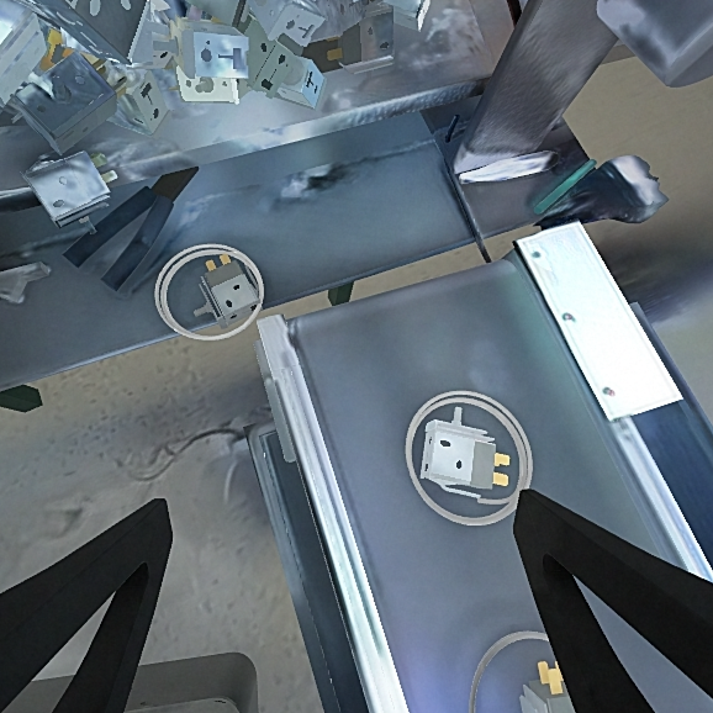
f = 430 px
The camera sees the boxy electrical component seen at x=455, y=454 at a depth of 11.2 inches.
The distance from the camera to point x=384, y=645 is 10.4 inches.
Point x=286, y=288 has a depth from the camera of 14.4 inches.
Point x=270, y=449 has a depth from the camera of 21.3 inches.
The distance from the boxy electrical component seen at x=455, y=454 to point x=627, y=635 is 6.1 inches.
The camera sees point x=666, y=470 at a depth of 23.5 inches.
As the crow flies, point x=270, y=449 to point x=347, y=349 is 10.8 inches.
